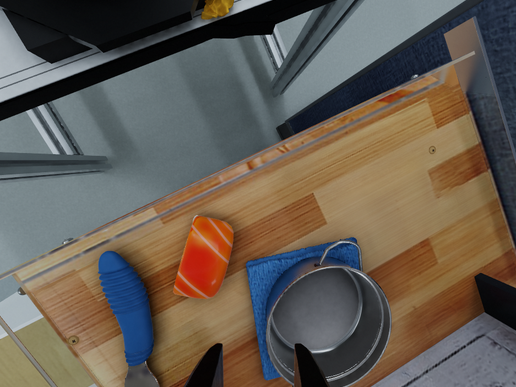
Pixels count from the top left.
Question: Would the gripper still be short of the fork after advancing 0.1 meters in the direction it points? Reply YES or NO.
Answer: NO

Question: How far must the end effector move forward until its tips are level with the silver metal pot?
Answer: About 0.080 meters

Question: Distance from the end of the fingers to point [467, 97], please.
Answer: About 0.277 meters

